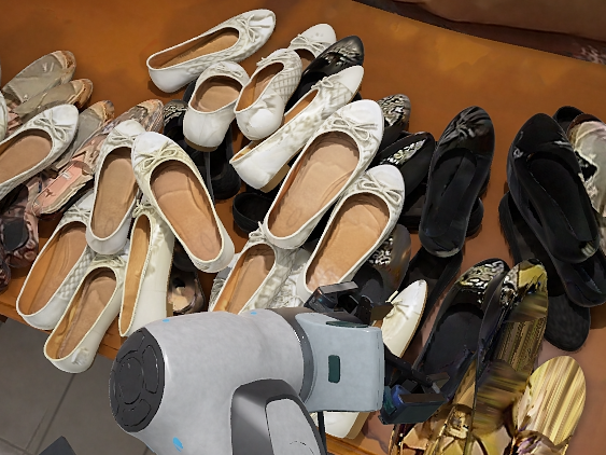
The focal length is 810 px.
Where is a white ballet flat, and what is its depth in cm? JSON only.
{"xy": [186, 210], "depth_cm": 117.0}
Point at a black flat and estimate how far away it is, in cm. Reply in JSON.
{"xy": [446, 231], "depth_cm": 107.1}
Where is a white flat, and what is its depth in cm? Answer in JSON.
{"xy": [244, 31], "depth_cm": 138.6}
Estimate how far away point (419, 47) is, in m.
1.34
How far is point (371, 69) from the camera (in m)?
1.34
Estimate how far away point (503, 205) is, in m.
1.15
